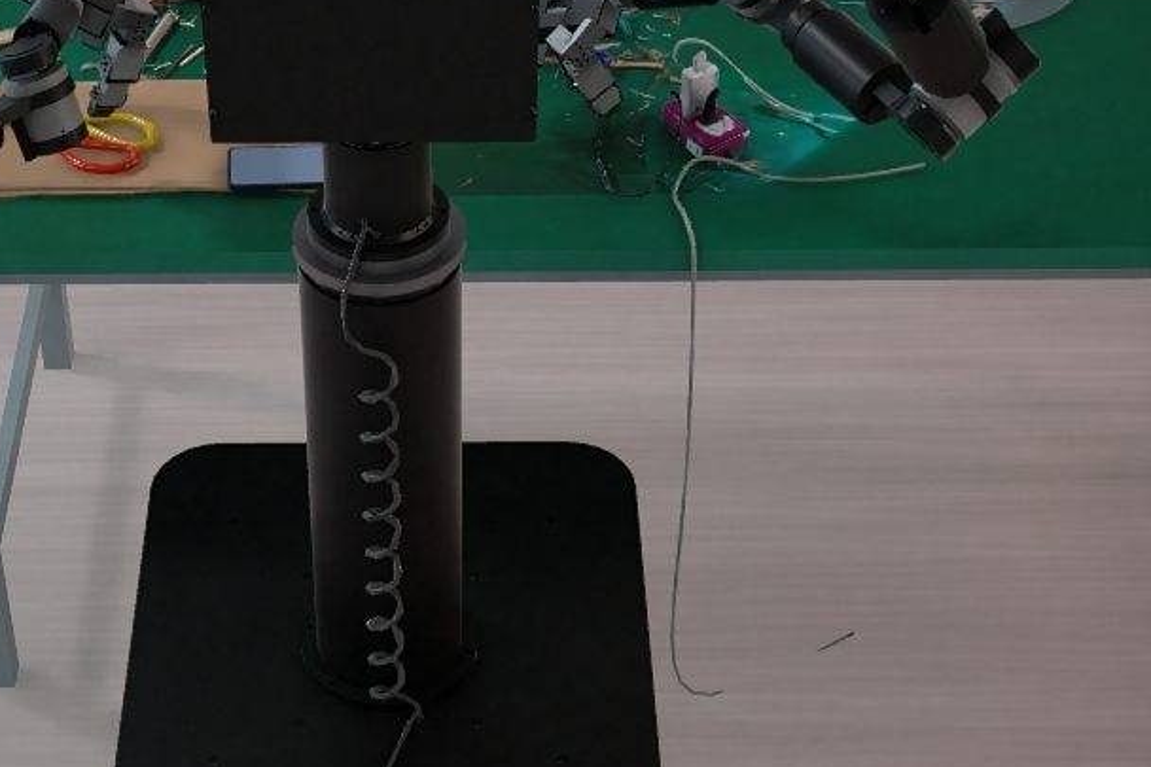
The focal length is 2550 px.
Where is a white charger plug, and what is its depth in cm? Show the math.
Pixel: (697, 76)
Opposite edges: (697, 113), (702, 51)
Apparent size = √((702 − 697)² + (113 − 51)²) = 62 px
Physical size ≈ 7.4 cm
Depth = focal length × physical size / apparent size = 2550 × 7.4 / 62 = 304.4 cm
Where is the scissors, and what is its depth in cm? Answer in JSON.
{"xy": [103, 142], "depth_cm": 290.8}
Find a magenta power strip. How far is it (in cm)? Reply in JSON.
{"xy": [735, 137], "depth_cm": 288.6}
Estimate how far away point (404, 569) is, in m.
2.588
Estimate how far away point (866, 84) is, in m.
2.525
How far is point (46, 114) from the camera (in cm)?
256.1
